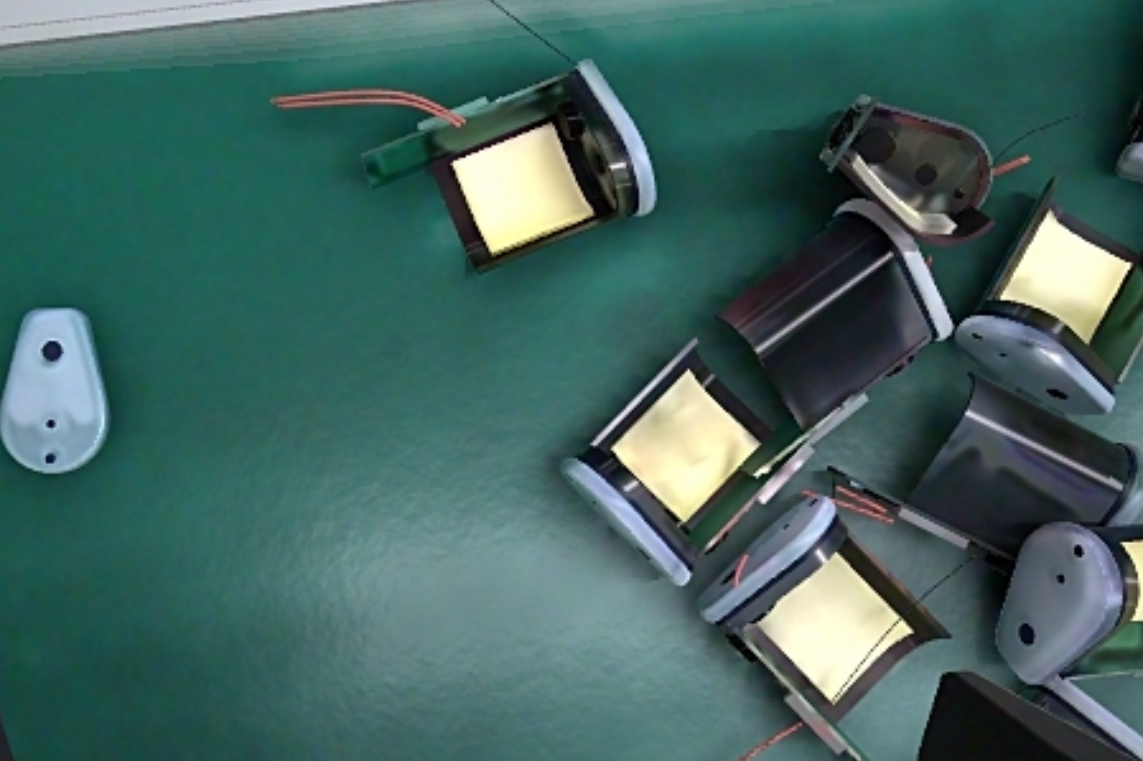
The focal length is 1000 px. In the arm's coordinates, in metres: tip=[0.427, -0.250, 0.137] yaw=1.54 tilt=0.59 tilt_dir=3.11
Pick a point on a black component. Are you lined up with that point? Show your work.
Black component: at (815, 349)
Spot straight below the gripper: (463, 616)
Error right in the picture ≈ 0.074 m
Error up in the picture ≈ 0.055 m
Picture right, in the arm's axes = (cos(yaw), sin(yaw)) = (cos(1.54), sin(1.54)) = (0.031, 1.000)
Picture up, in the arm's axes = (-sin(yaw), cos(yaw)) = (-1.000, 0.031)
Move = error right × picture right + error up × picture up = 0.074 × (0.031, 1.000) + 0.055 × (-1.000, 0.031) = (-0.053, 0.076) m
New position = tip + move = (0.427, -0.250) + (-0.053, 0.076) = (0.374, -0.174) m
Length of the move = √((-0.053)² + 0.076²) = 0.093 m
Lined up (within 0.02 m)? 0.093 ≥ 0.02, so no
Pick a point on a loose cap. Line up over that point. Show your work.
Loose cap: at (64, 383)
Spot straight below the gripper: (463, 616)
Error right in the picture ≈ -0.086 m
Error up in the picture ≈ 0.051 m
Picture right, in the arm's axes = (cos(yaw), sin(yaw)) = (cos(1.54), sin(1.54)) = (0.031, 1.000)
Picture up, in the arm's axes = (-sin(yaw), cos(yaw)) = (-1.000, 0.031)
Move = error right × picture right + error up × picture up = -0.086 × (0.031, 1.000) + 0.051 × (-1.000, 0.031) = (-0.054, -0.084) m
New position = tip + move = (0.427, -0.250) + (-0.054, -0.084) = (0.373, -0.334) m
Length of the move = √((-0.054)² + (-0.084)²) = 0.100 m
Lined up before moving (within 0.02 m)? 0.100 ≥ 0.02, so no
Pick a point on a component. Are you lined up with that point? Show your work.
Component: at (533, 184)
Spot straight below the gripper: (463, 616)
Error right in the picture ≈ 0.017 m
Error up in the picture ≈ 0.096 m
Picture right, in the arm's axes = (cos(yaw), sin(yaw)) = (cos(1.54), sin(1.54)) = (0.031, 1.000)
Picture up, in the arm's axes = (-sin(yaw), cos(yaw)) = (-1.000, 0.031)
Move = error right × picture right + error up × picture up = 0.017 × (0.031, 1.000) + 0.096 × (-1.000, 0.031) = (-0.095, 0.020) m
New position = tip + move = (0.427, -0.250) + (-0.095, 0.020) = (0.332, -0.230) m
Length of the move = √((-0.095)² + 0.020²) = 0.097 m
Lined up (within 0.02 m)? 0.097 ≥ 0.02, so no
